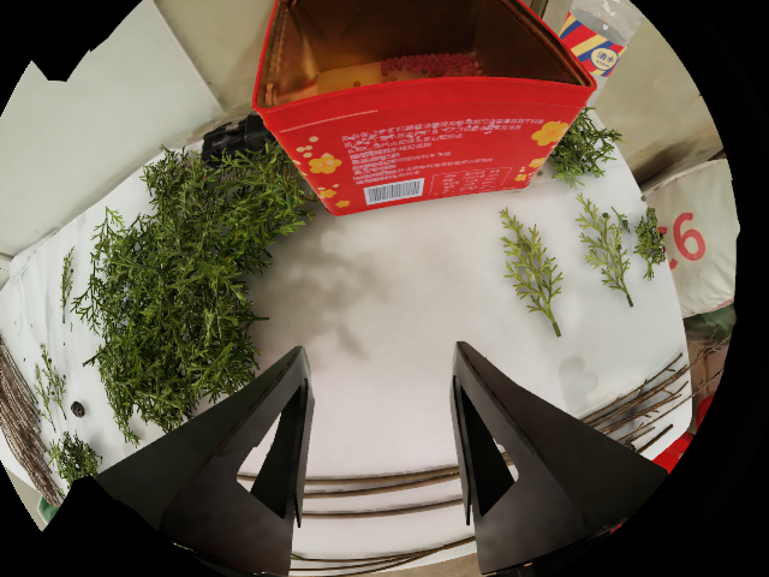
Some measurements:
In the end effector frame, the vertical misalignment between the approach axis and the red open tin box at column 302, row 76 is 13 cm up.
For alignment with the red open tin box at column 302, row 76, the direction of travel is left.
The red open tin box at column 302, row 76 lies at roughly 19 cm from the camera.
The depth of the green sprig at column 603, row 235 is 19 cm.
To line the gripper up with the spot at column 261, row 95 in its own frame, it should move 6 cm to the left and 10 cm up.
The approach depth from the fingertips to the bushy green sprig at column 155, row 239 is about 12 cm.
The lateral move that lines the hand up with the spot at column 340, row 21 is 4 cm to the left.
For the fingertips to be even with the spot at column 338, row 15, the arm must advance 22 cm.
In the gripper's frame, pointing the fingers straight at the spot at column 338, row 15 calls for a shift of 4 cm to the left and 20 cm up.
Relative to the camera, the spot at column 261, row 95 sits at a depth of 11 cm.
